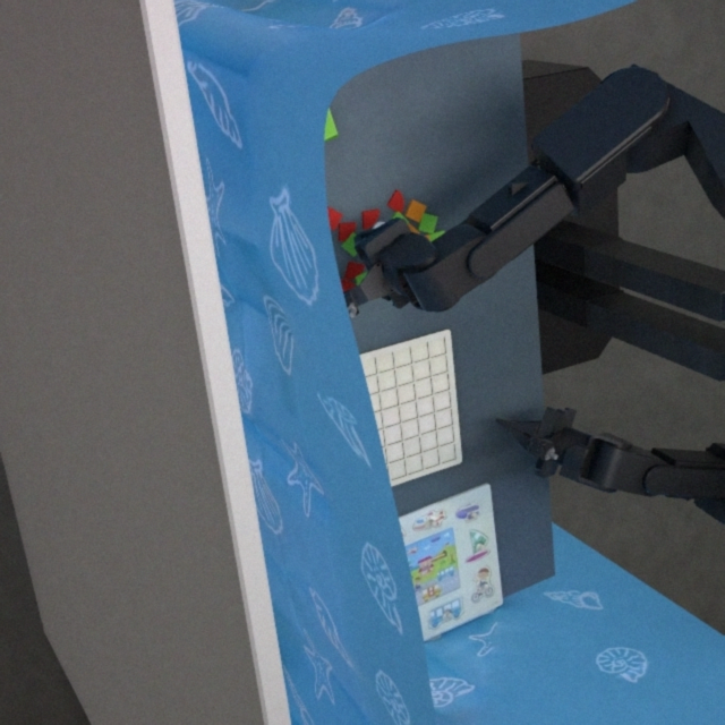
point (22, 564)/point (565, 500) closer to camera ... Point (22, 564).
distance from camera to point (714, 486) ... 1.79 metres.
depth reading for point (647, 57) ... 2.76 metres.
